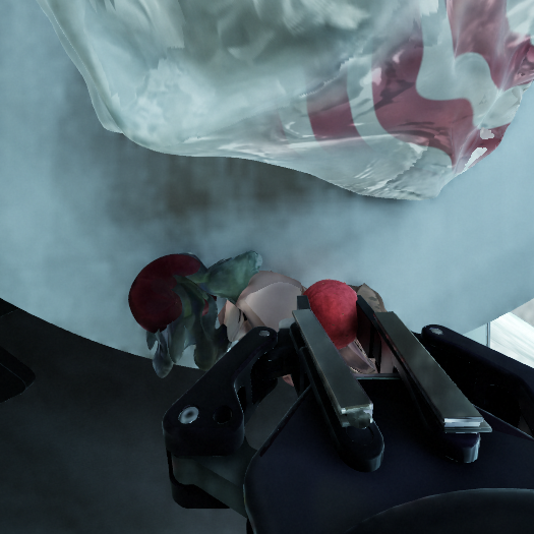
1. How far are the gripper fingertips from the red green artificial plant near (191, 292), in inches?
My estimate: 5.4 in.
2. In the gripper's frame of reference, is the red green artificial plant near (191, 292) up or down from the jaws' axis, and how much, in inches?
It's 0.7 in down.
